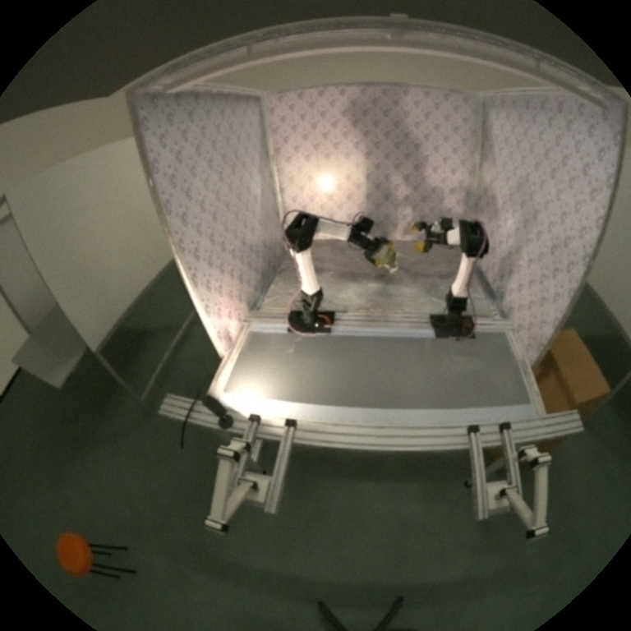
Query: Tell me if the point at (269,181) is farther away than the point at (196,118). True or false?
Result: true
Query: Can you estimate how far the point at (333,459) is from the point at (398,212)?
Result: Approximately 5.1 feet.
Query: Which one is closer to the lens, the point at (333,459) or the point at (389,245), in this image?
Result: I'd say the point at (389,245).
